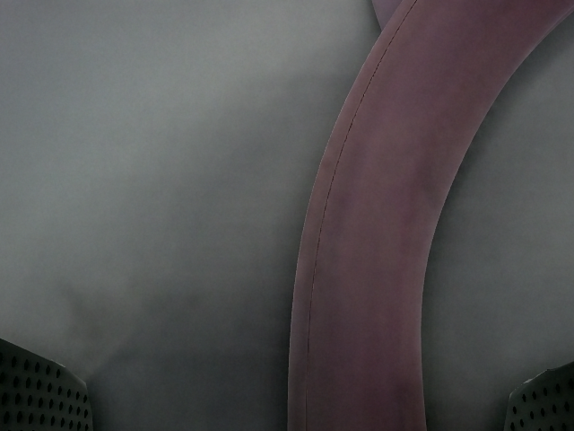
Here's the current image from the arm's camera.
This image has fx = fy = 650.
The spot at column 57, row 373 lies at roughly 0.072 m from the camera.
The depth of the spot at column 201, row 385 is 0.092 m.
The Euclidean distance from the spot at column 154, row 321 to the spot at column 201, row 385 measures 0.012 m.
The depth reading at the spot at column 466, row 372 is 0.092 m.
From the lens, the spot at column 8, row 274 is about 0.098 m away.
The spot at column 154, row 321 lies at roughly 0.096 m from the camera.
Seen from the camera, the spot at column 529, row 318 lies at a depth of 0.095 m.
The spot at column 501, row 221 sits 0.101 m from the camera.
